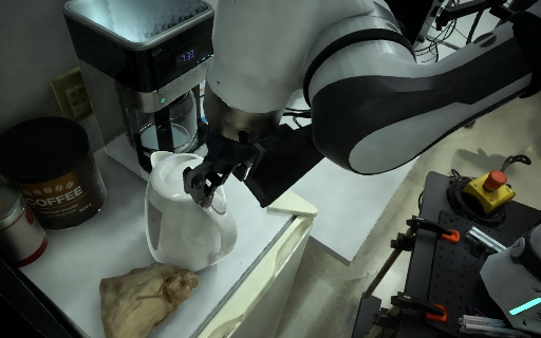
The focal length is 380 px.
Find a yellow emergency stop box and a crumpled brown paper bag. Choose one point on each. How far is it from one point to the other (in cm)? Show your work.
Yellow emergency stop box: pixel (485, 203), depth ≈ 90.4 cm
Crumpled brown paper bag: pixel (123, 299), depth ≈ 62.4 cm
Offset across the image ≈ 76.5 cm
Depth offset = 90.4 − 62.4 = 28.0 cm
Distance = √(offset across the image² + depth offset²) = √(76.5² + 28.0²) = 81.5 cm
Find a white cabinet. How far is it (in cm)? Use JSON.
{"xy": [267, 290], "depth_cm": 77.4}
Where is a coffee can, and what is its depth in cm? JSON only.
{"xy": [55, 212], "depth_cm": 72.3}
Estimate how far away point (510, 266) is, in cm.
70.8
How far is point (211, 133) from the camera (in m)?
0.424
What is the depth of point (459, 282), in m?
0.805
